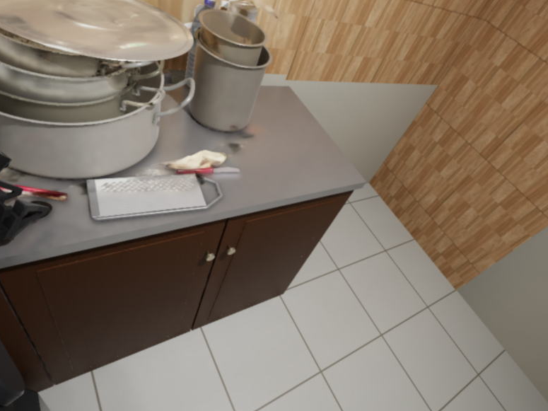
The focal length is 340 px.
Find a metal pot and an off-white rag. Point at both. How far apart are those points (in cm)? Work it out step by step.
Metal pot: at (218, 95), depth ≈ 90.6 cm
Off-white rag: at (215, 158), depth ≈ 90.3 cm
Gap in the image plane ≈ 16.6 cm
Depth gap = 90.6 − 90.3 = 0.3 cm
Distance = √(gap in the image plane² + depth gap²) = √(16.6² + 0.3²) = 16.6 cm
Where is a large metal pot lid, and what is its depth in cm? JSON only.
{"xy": [76, 22], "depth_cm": 64.7}
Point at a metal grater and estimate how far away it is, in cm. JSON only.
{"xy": [125, 189], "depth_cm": 74.9}
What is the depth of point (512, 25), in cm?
161.4
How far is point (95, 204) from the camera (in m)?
0.700
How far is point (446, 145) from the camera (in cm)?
199.1
